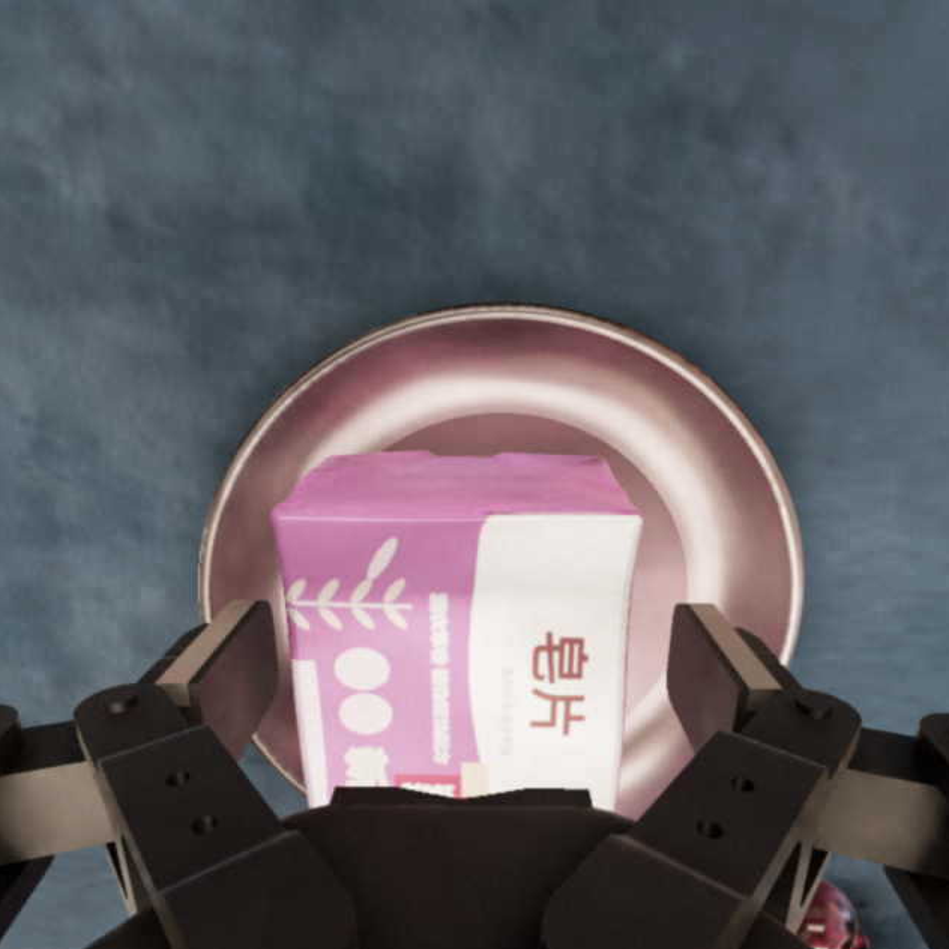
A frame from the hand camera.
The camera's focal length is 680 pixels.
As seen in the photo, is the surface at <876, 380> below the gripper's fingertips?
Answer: No.
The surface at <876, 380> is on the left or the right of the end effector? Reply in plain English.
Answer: Compared with the jaws, the surface at <876, 380> is off to the right.
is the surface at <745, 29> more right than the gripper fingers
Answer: yes
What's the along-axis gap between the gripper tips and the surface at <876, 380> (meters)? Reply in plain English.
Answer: To be level with the surface at <876, 380>, the gripper must still advance 0.026 m.
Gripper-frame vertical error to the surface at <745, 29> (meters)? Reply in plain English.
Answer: For the arm to point straight at the surface at <745, 29>, its up/down shift in the end effector's frame is 0.116 m up.
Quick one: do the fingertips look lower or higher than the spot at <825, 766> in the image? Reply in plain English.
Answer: The fingertips are higher in the image.
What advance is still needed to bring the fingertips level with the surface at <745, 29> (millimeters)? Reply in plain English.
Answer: The approach depth from the fingertips to the surface at <745, 29> is about 26 mm.
